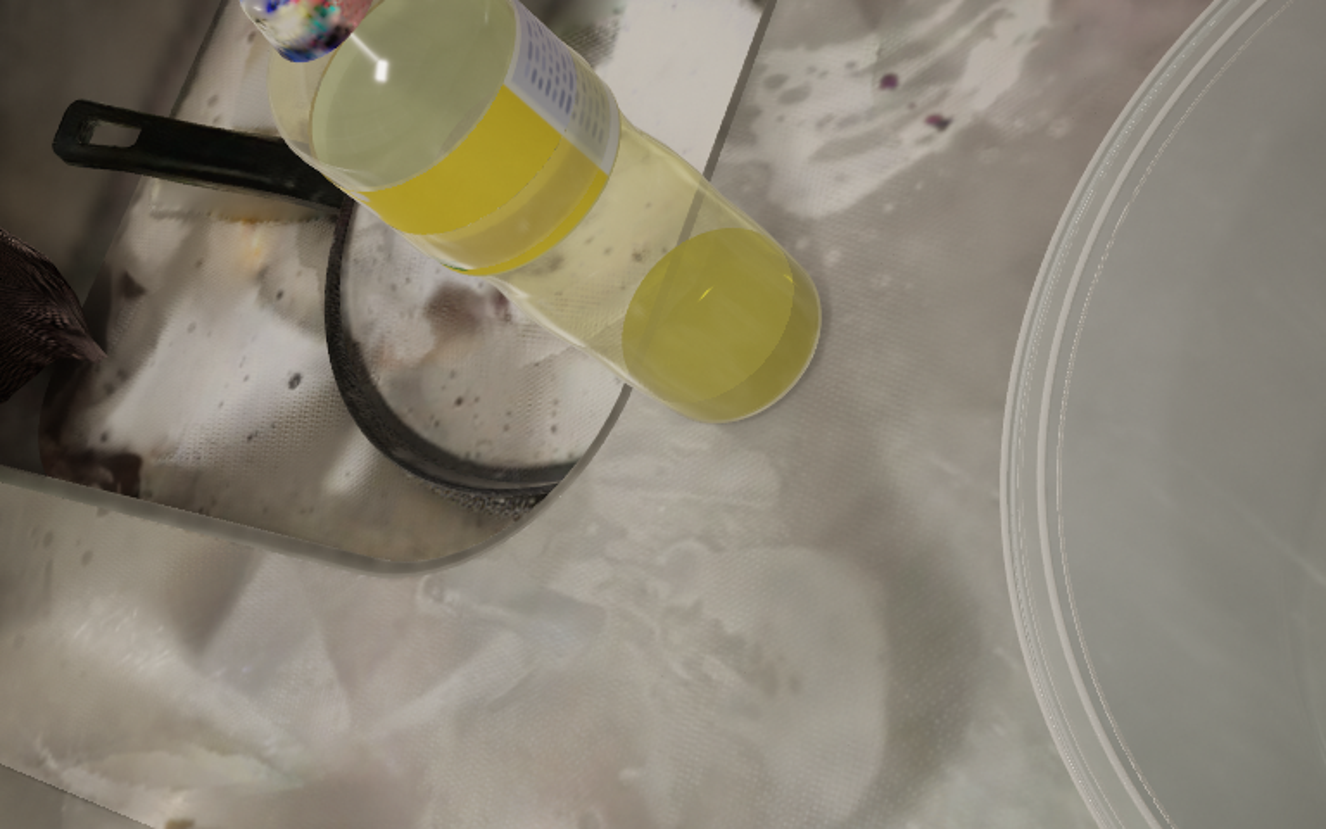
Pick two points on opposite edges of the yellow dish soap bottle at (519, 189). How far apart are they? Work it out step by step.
Real size ≈ 6.4 cm
Opposite edges: (455, 270), (605, 83)
Size in pixels = √((605 − 455)² + (270 − 83)²) = 240 px
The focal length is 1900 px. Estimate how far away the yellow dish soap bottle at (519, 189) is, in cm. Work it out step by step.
Depth = focal length × real size ÷ size in pixels = 1900 × 6.4 ÷ 240 = 50.7 cm
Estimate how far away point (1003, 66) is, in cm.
60.5
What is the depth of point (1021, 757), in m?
0.509
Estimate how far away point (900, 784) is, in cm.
52.5
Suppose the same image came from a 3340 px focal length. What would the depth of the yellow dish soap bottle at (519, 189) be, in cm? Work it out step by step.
Depth = focal length × real size ÷ size in pixels = 3340 × 6.4 ÷ 240 = 89.1 cm
